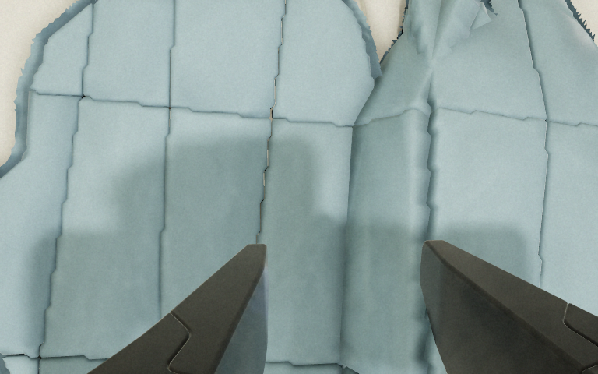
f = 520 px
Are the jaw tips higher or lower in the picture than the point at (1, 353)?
Higher

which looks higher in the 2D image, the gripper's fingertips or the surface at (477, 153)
The surface at (477, 153)

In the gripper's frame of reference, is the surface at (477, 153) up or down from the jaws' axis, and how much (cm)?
1.2 cm down

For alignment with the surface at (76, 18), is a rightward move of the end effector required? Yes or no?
No

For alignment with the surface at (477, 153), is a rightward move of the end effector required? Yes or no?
Yes

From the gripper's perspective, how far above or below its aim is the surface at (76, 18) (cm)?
3.9 cm up

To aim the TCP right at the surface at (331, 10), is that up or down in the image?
Up

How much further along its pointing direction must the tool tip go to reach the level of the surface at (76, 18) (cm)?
16.7 cm

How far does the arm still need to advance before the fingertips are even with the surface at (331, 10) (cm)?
18.9 cm

